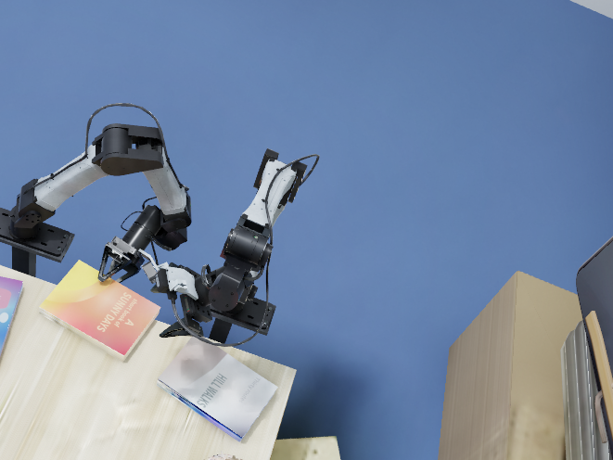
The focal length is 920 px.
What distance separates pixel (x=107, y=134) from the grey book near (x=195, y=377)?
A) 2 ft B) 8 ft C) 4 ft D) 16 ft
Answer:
A
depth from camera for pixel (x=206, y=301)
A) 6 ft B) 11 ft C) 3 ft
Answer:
A
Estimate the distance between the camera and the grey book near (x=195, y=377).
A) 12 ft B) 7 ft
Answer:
B
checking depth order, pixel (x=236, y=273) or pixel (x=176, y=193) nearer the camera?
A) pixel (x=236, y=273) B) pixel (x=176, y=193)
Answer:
A
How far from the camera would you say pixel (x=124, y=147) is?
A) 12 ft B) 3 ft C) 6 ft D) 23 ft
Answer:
C
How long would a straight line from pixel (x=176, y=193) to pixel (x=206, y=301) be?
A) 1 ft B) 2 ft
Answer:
A
